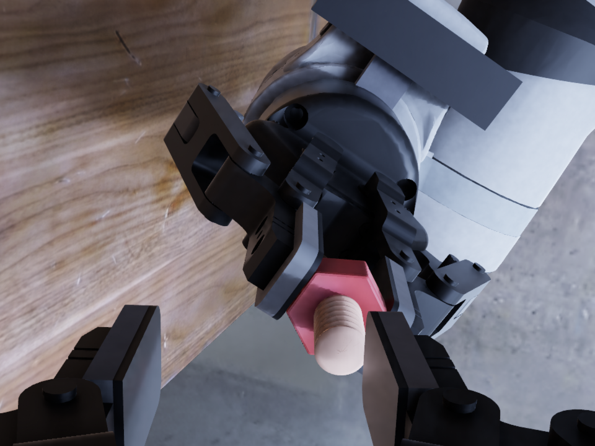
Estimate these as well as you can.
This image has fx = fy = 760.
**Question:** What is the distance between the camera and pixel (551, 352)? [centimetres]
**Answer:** 105.3 cm.

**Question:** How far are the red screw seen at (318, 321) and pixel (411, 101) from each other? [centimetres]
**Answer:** 19.6 cm.

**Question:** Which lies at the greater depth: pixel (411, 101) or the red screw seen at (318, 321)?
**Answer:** Pixel (411, 101).

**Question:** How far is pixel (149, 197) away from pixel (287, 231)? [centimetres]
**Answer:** 34.9 cm.

